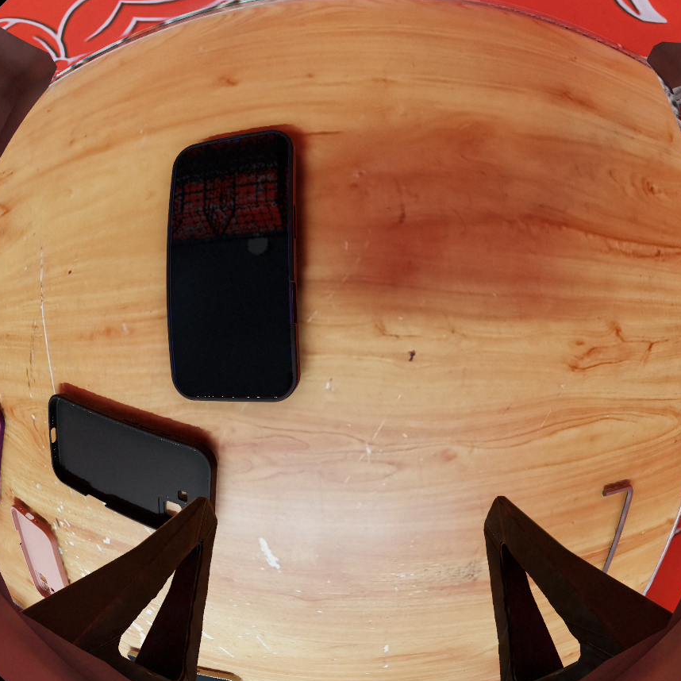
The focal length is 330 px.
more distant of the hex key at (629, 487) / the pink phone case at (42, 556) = pink phone case
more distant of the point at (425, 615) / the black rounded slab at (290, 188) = point at (425, 615)
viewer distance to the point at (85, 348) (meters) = 0.19
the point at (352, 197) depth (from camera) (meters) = 0.17
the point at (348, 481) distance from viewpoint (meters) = 0.18
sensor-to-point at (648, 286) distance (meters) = 0.16
